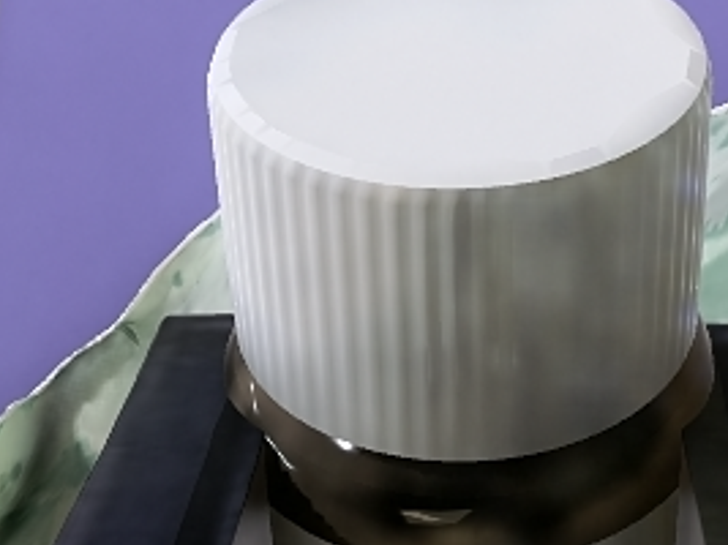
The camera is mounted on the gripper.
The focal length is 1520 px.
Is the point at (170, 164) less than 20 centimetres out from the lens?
no
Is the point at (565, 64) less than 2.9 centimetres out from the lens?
no
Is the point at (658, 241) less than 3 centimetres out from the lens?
no
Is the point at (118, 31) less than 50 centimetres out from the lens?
yes
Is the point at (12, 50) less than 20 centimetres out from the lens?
no
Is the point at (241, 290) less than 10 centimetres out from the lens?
yes
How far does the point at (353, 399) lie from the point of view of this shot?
About 6.2 centimetres.
